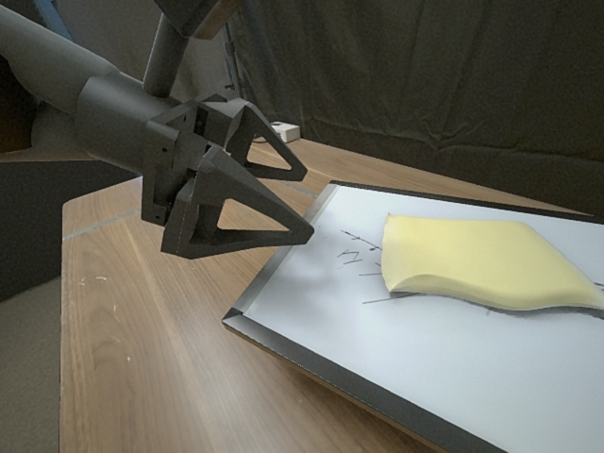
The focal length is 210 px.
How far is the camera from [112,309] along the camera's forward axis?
0.967 feet

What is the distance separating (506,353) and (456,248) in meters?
0.063

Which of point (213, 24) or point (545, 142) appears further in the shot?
point (545, 142)

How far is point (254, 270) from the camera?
33.7 centimetres

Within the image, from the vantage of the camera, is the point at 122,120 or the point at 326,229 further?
the point at 326,229

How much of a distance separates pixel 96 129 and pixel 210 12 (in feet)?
0.283

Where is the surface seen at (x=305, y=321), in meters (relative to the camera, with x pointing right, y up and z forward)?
(0.001, -0.062, 0.140)

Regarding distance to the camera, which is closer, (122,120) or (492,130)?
(122,120)

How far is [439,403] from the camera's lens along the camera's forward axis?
104mm

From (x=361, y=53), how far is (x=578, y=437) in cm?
66.8

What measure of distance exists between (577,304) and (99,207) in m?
0.782

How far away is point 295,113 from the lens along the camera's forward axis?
0.792m

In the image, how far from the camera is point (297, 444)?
185 millimetres

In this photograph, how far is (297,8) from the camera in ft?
1.895

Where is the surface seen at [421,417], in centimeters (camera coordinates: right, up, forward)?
(5.4, -8.7, 10.0)

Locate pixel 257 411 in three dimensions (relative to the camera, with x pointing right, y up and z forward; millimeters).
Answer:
(-45, -178, 204)

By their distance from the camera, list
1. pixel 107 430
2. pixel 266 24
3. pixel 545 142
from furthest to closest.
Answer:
pixel 266 24 → pixel 545 142 → pixel 107 430

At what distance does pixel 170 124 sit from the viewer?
10.4 cm

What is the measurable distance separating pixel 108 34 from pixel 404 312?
6.523ft

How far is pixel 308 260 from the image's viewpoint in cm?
18.0

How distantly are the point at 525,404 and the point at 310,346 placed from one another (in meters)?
0.101

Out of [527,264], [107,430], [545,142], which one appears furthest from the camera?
[545,142]

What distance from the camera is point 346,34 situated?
0.526 metres
